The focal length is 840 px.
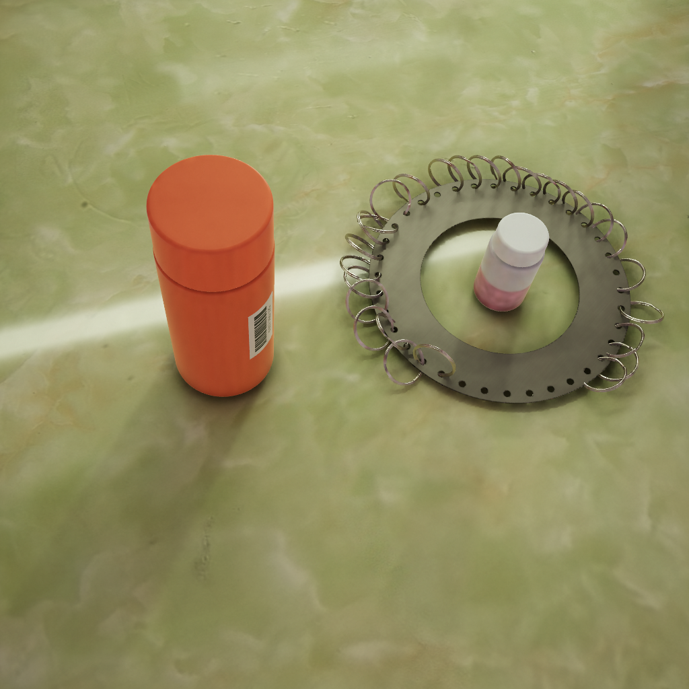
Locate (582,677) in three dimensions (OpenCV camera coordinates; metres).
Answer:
(0.101, 0.141, 0.357)

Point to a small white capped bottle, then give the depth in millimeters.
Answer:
[496, 275], 419 millimeters

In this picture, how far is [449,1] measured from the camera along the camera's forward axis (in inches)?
22.19

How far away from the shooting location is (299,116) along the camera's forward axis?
0.502 metres

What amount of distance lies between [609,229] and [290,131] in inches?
7.52

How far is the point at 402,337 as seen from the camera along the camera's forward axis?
1.404 feet

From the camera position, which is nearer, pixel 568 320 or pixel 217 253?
pixel 217 253

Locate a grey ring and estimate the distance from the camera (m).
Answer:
[424,325], 0.432 m

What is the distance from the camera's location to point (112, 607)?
0.356m

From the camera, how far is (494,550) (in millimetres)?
381

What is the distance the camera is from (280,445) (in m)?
0.398

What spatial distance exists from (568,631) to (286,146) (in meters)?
0.300

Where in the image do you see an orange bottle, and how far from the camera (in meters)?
(236, 337), 0.359 meters

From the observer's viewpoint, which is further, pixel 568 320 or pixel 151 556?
pixel 568 320

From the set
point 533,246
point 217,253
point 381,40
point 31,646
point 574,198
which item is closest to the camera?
point 217,253

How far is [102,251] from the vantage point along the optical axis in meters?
0.444

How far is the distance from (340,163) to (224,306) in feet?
0.597

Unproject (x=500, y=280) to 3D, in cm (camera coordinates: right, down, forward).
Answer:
(7.8, -3.2, 42.0)

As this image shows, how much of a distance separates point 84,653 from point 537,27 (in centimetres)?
46.1

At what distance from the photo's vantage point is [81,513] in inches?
14.77
